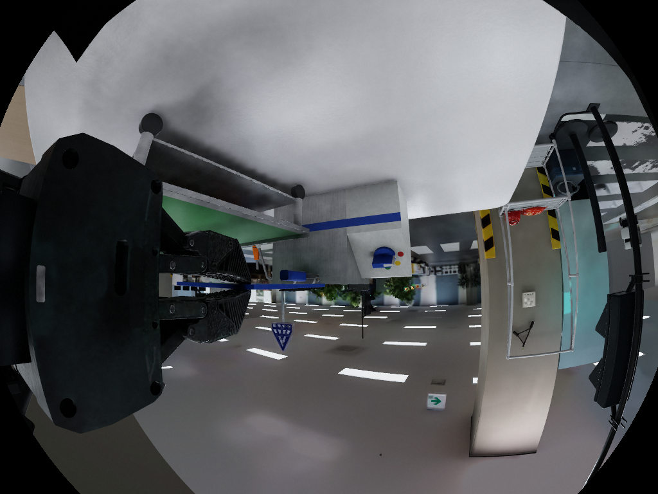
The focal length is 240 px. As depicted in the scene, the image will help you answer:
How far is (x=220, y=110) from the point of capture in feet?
0.554

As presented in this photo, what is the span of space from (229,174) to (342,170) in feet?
0.457

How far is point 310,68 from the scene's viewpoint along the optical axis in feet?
0.440

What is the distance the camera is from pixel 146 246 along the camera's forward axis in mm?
63

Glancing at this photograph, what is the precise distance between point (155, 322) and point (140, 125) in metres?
0.180

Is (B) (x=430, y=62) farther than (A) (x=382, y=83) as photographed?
No

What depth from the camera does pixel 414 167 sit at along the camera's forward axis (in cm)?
28.0

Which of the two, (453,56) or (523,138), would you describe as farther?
(523,138)

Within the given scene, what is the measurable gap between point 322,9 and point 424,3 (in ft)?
0.185

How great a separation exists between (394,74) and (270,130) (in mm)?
124

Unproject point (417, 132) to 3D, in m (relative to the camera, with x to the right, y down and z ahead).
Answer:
(0.087, -0.112, 0.207)

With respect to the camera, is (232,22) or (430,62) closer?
(232,22)

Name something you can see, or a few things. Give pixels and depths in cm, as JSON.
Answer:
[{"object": "rack", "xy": [520, 204], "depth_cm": 128.9}, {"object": "long black bar", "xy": [600, 236], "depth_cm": 82.4}]

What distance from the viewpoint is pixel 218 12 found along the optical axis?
0.258ft

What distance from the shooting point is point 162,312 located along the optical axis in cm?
8.2

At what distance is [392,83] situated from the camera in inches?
5.75

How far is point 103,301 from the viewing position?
43mm

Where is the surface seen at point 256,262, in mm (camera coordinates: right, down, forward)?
(-149, 33, 483)
